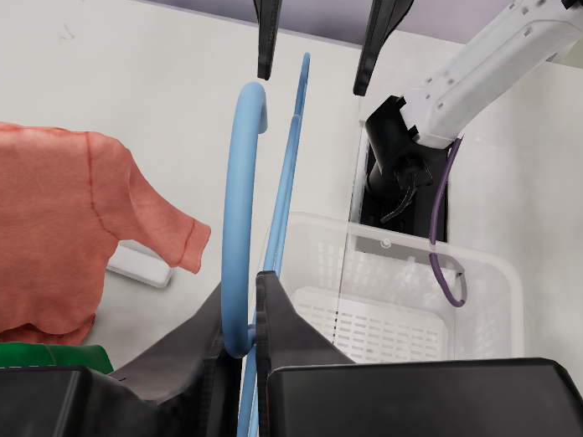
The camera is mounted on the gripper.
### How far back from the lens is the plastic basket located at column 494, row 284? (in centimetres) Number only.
55.6

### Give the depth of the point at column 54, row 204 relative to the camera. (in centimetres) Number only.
35.0

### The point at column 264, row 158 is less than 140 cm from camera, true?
Yes.

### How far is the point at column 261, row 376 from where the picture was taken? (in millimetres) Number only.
83

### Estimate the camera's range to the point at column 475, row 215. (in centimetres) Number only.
69.2

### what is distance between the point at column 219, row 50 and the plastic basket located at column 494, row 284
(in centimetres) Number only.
51.6

